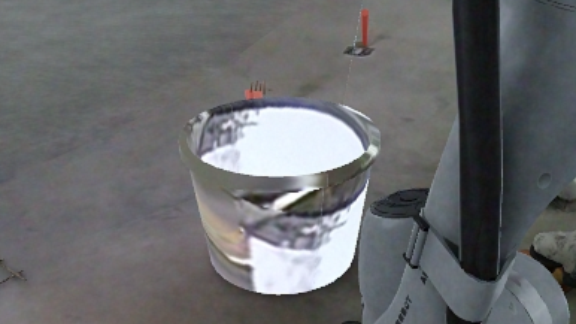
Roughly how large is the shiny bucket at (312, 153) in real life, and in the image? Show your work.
Real size ≈ 25.7 cm
Edge pixels: (195, 195), (365, 195)
Size in pixels = 365 - 195 = 170 px
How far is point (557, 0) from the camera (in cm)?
31.1
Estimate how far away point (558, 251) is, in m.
0.95
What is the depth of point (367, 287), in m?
0.53
